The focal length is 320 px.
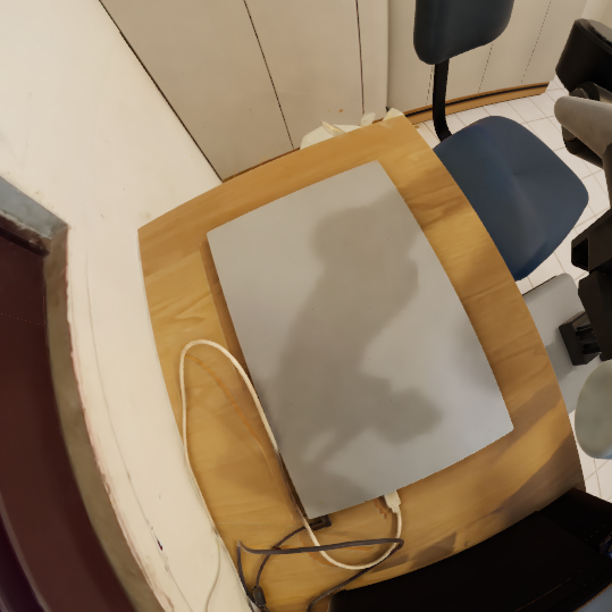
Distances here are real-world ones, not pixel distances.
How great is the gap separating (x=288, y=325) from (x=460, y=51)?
742 mm

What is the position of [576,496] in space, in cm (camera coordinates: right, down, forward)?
(31.9, 23.1, 22.8)

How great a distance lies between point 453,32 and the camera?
0.44 meters

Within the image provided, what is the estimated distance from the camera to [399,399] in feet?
1.00

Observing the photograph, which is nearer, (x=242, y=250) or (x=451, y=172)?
(x=242, y=250)

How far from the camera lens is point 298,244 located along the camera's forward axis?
0.36 metres

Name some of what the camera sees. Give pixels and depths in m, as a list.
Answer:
- silver laptop (368, 335): 0.325 m
- dark office chair (504, 164): 0.677 m

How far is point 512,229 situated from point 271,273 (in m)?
0.62

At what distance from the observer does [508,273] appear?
13.05 inches

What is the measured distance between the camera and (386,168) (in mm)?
390

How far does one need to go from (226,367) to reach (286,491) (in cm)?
16.3

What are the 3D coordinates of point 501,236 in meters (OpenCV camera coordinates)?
(0.461, -0.159, 0.635)

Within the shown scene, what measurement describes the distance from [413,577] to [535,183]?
900mm

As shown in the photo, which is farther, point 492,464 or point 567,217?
point 567,217

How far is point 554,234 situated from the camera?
613 millimetres

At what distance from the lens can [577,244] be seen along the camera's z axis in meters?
0.13

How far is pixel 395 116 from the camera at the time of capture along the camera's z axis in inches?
16.20

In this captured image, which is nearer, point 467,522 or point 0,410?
point 0,410
